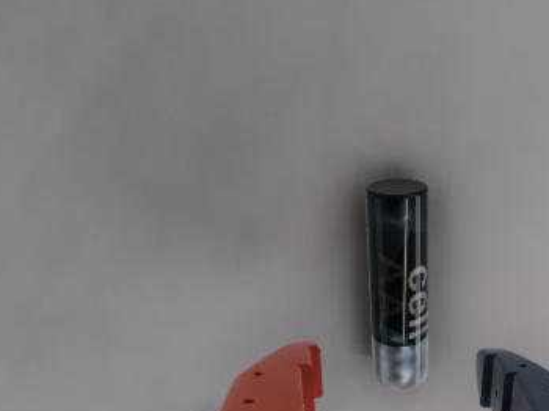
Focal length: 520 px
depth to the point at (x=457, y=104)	11 centimetres
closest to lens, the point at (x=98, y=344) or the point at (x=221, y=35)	The point at (x=221, y=35)
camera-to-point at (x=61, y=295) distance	15 centimetres
